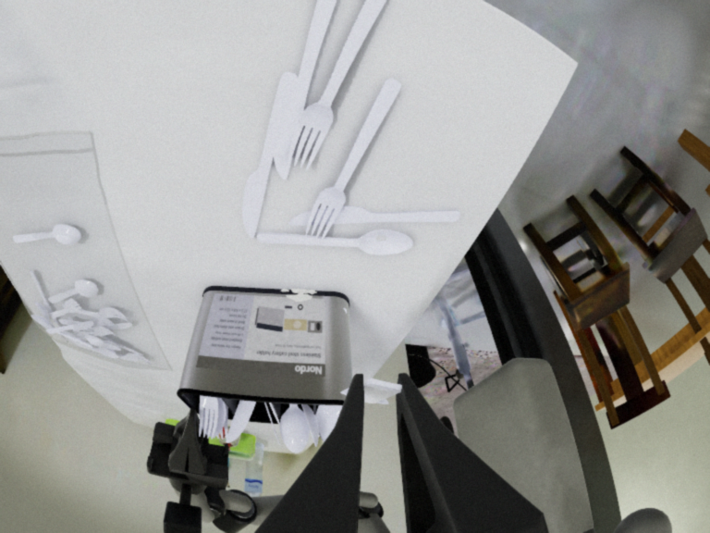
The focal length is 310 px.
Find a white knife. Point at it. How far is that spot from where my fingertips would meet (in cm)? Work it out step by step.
Where the fingertips would meet: pixel (380, 383), depth ≈ 11.6 cm
White knife: pixel (362, 213), depth ≈ 27.7 cm
Forward = object depth - fingertip depth = 27.7 - 11.6 = 16.1 cm
Right of the fingertips ≈ -0.3 cm
Down from the fingertips ≈ -9.3 cm
Straight-line distance = sqrt(forward^2 + right^2 + down^2) = sqrt(16.1^2 + (-0.3)^2 + (-9.3)^2) = 18.6 cm
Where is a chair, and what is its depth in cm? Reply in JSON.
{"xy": [599, 285], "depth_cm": 87.5}
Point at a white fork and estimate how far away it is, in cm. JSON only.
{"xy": [334, 194], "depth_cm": 25.8}
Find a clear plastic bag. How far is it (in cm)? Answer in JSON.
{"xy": [55, 276], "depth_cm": 29.7}
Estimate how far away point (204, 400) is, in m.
0.292
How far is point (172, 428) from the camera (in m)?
0.313
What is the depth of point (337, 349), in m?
0.306
